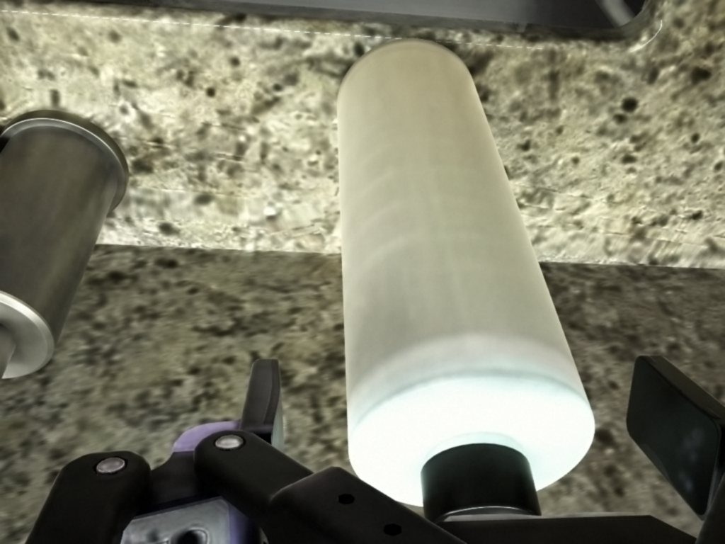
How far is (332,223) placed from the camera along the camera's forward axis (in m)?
0.335

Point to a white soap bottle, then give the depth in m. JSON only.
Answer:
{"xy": [490, 322], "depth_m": 0.153}

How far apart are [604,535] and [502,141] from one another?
9.30 inches

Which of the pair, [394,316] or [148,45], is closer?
[394,316]

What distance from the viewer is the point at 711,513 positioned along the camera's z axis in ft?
0.294

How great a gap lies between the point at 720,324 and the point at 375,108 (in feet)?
0.735

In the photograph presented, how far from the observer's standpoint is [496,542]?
9.2 cm

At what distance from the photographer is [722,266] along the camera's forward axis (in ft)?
1.212

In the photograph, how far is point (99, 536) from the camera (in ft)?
0.290

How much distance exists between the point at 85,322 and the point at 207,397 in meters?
0.072

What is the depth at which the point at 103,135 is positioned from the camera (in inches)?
11.43

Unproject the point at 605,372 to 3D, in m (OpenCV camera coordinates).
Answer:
(0.114, 0.047, 0.306)

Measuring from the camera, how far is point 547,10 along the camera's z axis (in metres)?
0.301

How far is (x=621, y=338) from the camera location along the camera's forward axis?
323 mm

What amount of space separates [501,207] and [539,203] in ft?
0.485

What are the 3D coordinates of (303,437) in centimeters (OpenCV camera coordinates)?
(-2.4, 6.7, 26.6)

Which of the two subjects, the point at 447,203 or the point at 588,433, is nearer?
the point at 588,433

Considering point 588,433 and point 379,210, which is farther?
point 379,210
